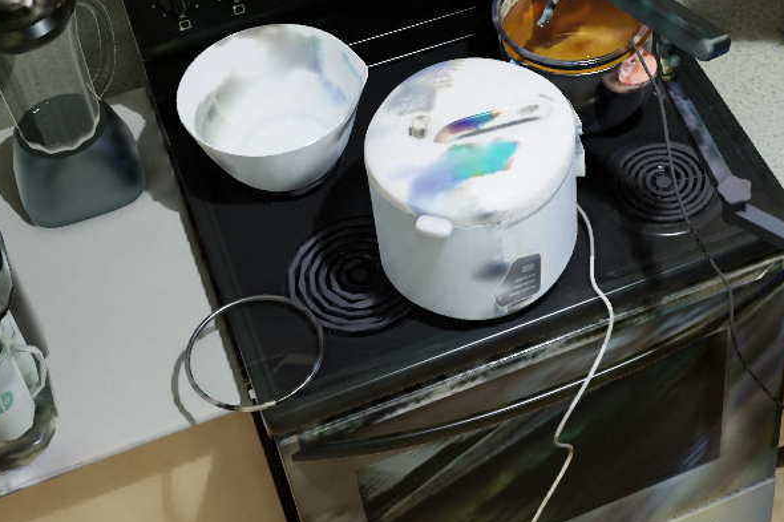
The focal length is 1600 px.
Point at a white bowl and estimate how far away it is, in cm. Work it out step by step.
Pixel: (267, 87)
Edge pixels: (215, 161), (337, 38)
Size in pixels = sqrt((337 - 215)**2 + (161 - 38)**2) = 173 px
Actual size ~ 24.9 cm
Distance = focal length * actual size / size in pixels = 1600 * 24.9 / 173 = 230.3 cm
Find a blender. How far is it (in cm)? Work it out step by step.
Pixel: (104, 160)
Edge pixels: (17, 184), (136, 144)
Size in pixels = sqrt((136 - 17)**2 + (184 - 144)**2) = 126 px
Actual size ~ 17.0 cm
Distance = focal length * actual size / size in pixels = 1600 * 17.0 / 126 = 215.9 cm
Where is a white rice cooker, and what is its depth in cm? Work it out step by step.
Pixel: (453, 197)
Edge pixels: (463, 318), (477, 58)
Size in pixels = sqrt((477 - 463)**2 + (318 - 58)**2) = 260 px
Actual size ~ 33.1 cm
Distance = focal length * actual size / size in pixels = 1600 * 33.1 / 260 = 203.7 cm
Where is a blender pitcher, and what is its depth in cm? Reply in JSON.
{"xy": [43, 73], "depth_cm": 208.4}
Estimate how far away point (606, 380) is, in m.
2.12
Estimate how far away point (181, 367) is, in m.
2.09
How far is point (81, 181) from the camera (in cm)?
222.1
